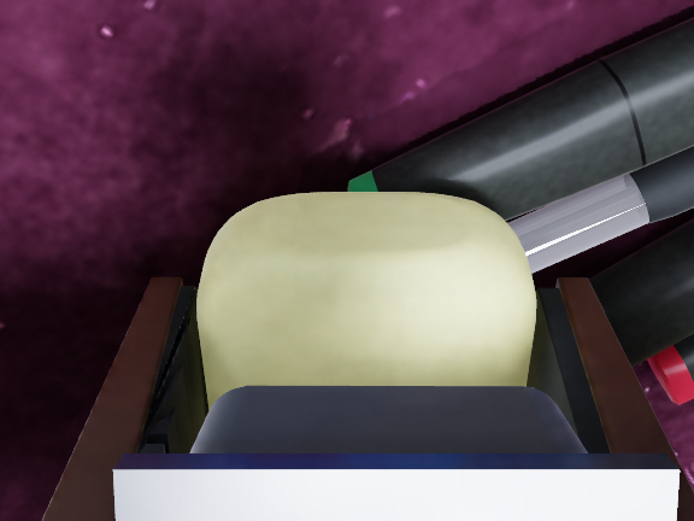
I'd like the distance from the camera to the surface at [390, 202]. 12.2 cm
Depth comparison between the surface at [222, 239] and the surface at [693, 367]: which is farther? the surface at [693, 367]
Which is nearer in depth, the surface at [353, 270] or the surface at [670, 263]? the surface at [353, 270]
Guess how far the surface at [645, 293] is from the lens. 14.9 cm
What distance separates the surface at [539, 106] from the camera? 13.0 cm
Between the surface at [353, 270] and the surface at [693, 367], how far is it? 7.9 cm
Length of the straight line joining the surface at [390, 202] and the surface at [539, 106]? 2.7 cm
